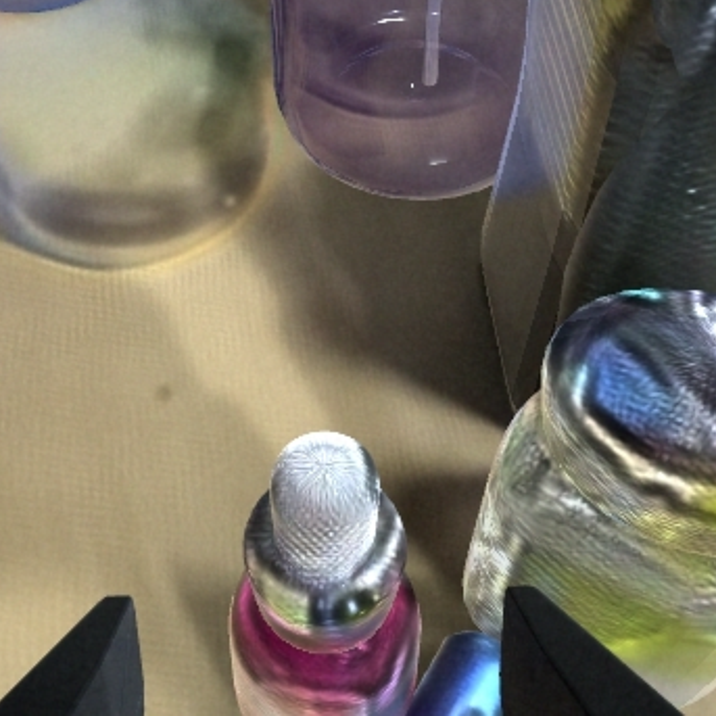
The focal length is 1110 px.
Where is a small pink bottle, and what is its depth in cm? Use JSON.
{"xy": [330, 581], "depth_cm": 14.6}
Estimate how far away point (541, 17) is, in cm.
18.2
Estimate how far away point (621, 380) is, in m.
0.14
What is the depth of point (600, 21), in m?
0.15
